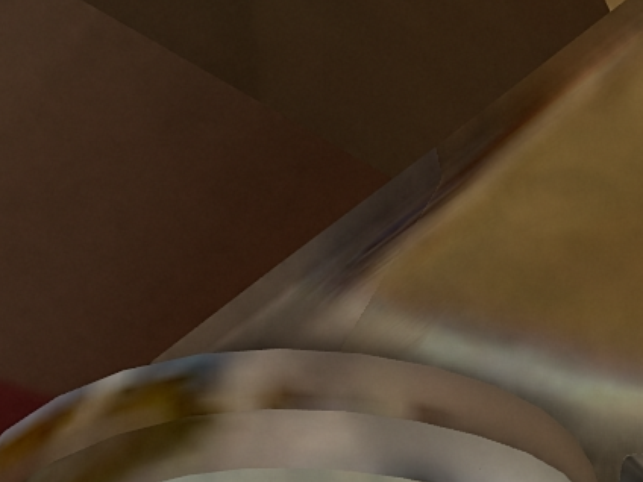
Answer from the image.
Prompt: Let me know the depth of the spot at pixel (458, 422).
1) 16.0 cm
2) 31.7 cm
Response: 1

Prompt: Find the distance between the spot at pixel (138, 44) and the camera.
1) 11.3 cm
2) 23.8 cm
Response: 2

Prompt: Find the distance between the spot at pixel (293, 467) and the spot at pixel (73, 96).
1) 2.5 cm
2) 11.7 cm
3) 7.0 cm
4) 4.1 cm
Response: 2

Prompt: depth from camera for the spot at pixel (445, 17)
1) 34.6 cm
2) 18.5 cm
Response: 1

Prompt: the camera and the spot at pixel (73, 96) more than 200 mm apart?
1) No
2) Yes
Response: 2

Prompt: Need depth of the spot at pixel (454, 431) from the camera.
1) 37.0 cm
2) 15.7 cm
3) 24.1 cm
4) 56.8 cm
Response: 2

